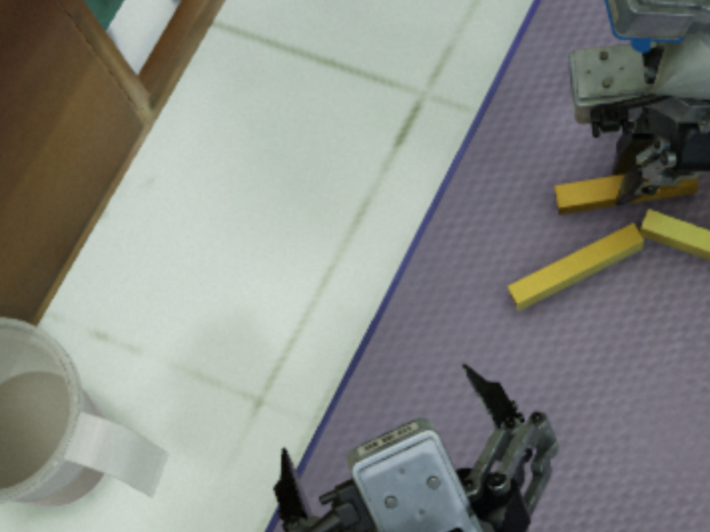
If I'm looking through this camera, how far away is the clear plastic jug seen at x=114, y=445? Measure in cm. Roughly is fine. approximately 95 cm
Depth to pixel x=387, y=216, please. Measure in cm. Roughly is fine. approximately 109 cm
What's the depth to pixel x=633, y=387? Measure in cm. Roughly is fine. approximately 102 cm
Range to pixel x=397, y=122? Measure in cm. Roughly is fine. approximately 112 cm
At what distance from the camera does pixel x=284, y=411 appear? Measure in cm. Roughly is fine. approximately 106 cm
